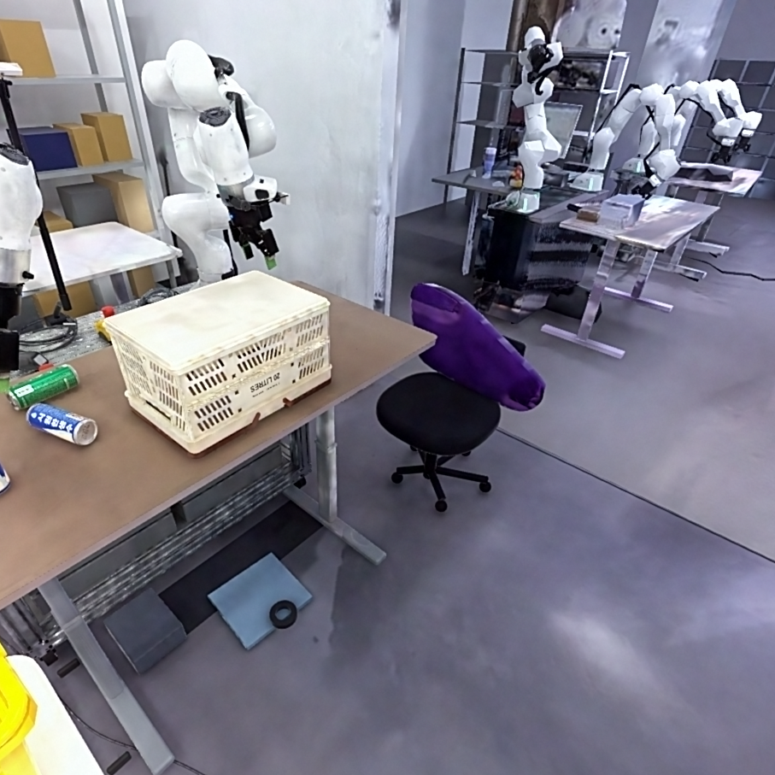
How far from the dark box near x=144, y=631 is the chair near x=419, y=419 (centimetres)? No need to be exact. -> ~111 cm
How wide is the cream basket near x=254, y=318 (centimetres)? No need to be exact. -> ~45 cm
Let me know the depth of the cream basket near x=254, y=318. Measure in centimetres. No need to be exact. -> ~94 cm
